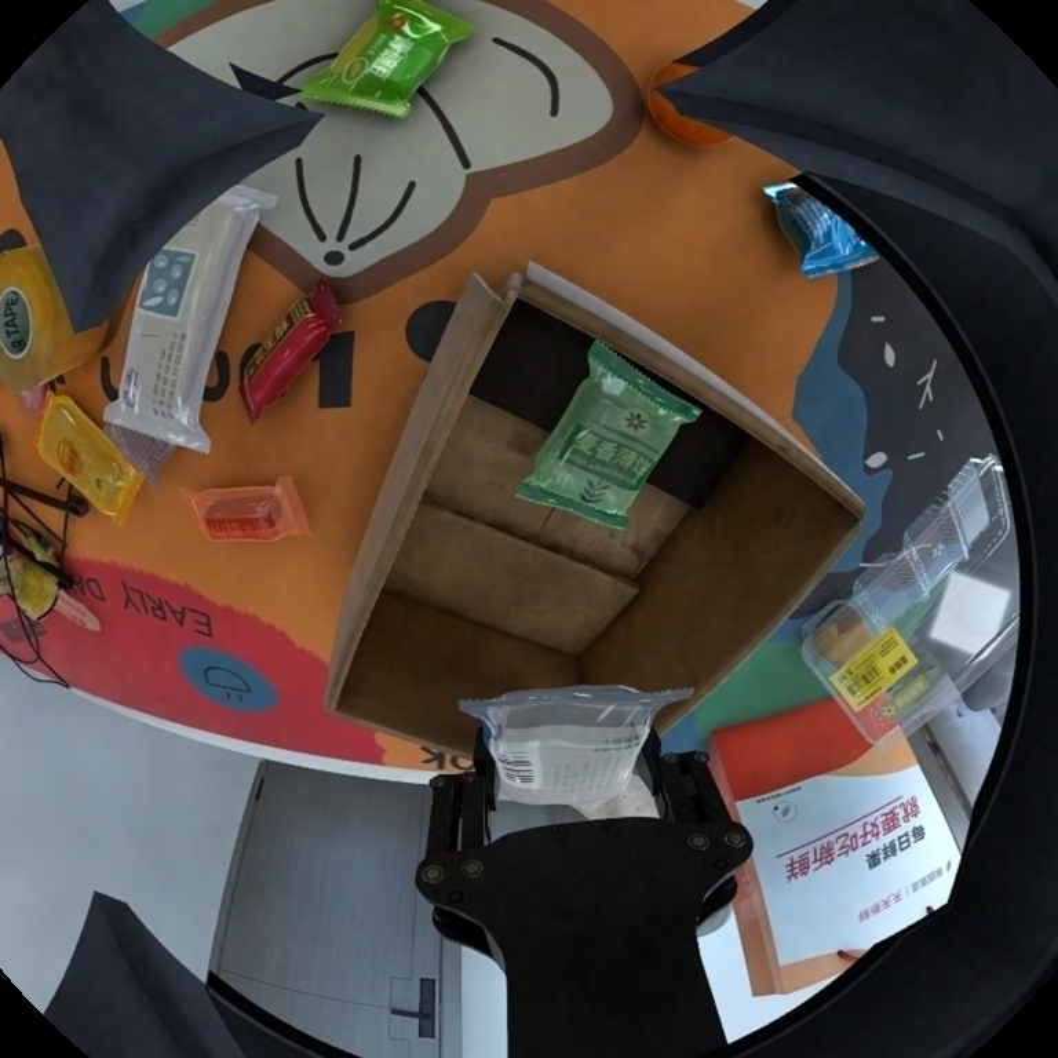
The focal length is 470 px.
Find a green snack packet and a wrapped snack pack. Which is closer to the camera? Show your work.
Green snack packet: pixel (619, 445), depth: about 20.5 cm
Wrapped snack pack: pixel (178, 306), depth: about 14.6 cm
Compare the depths: 14.6 < 20.5
Answer: wrapped snack pack
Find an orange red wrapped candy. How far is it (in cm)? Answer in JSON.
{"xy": [252, 522], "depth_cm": 21.9}
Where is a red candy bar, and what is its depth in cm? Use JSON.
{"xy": [281, 343], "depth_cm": 17.5}
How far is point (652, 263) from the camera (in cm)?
18.4
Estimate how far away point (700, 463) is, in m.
0.23
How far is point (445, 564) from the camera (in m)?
0.26
